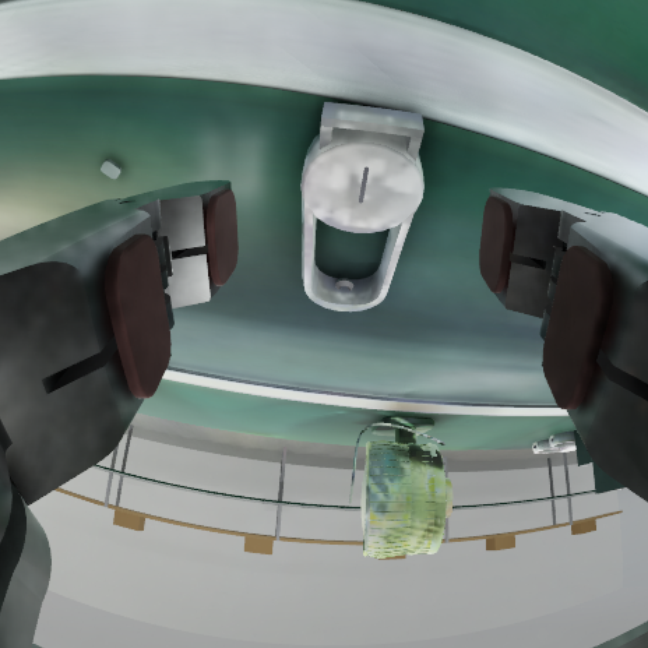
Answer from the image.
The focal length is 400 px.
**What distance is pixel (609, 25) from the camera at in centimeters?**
10.1 cm.

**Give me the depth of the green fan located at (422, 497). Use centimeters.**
48.0 cm.

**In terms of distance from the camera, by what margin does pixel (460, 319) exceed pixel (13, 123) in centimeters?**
15.9 cm.

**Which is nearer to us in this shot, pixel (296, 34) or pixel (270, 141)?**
Pixel (296, 34).

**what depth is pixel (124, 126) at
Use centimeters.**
18.1 cm.

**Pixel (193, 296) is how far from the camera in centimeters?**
11.7 cm.

